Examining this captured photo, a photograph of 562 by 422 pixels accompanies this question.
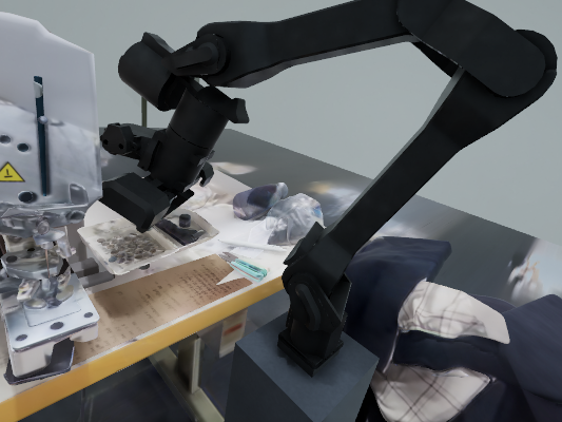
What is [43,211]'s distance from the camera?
218 millimetres

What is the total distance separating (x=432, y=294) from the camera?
0.583 meters

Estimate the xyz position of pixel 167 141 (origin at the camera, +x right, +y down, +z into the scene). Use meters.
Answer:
(-0.130, -0.078, 0.358)

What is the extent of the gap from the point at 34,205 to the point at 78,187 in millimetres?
29

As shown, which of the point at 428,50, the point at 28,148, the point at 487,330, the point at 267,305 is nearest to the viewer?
the point at 28,148

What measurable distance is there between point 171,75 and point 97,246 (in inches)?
9.96

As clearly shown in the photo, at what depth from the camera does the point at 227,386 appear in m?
1.161

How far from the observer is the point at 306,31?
0.282 m

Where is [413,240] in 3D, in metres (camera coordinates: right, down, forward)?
(0.386, 0.085, 0.910)

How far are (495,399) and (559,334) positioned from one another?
20.2 centimetres

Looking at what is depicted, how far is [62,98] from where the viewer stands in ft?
0.682

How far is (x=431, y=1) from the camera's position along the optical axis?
0.241m

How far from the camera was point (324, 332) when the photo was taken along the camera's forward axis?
0.373 meters

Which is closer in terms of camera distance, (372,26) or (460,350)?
(372,26)

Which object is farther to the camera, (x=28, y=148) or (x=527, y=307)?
(x=527, y=307)

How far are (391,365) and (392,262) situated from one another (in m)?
0.207

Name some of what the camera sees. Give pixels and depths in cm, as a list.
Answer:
- turquoise thread snips (233, 259): 58.4 cm
- dark purple cylinder (251, 200): 72.5 cm
- brown paper sheet (139, 313): 42.6 cm

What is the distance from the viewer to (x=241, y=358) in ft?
1.342
